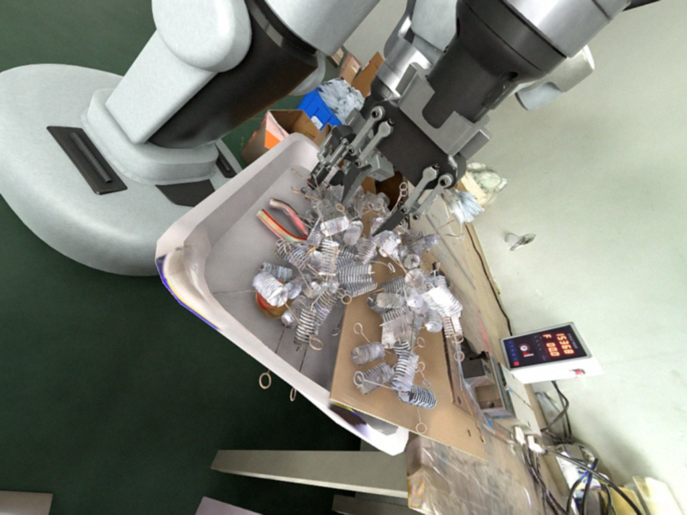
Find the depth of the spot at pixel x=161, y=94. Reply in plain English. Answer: Roughly 46.6 centimetres.
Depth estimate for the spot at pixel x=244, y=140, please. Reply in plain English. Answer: Around 139.3 centimetres.
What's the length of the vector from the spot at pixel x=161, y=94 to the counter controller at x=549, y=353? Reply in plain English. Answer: Close to 102.1 centimetres.
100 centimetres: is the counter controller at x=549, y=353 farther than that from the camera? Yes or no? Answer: no
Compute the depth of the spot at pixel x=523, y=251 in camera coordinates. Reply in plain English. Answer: Looks like 102.5 centimetres.
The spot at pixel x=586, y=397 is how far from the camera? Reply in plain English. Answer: About 63.1 centimetres from the camera.
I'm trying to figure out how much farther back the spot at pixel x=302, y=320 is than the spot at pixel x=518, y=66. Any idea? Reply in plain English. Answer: 12.4 centimetres, approximately.
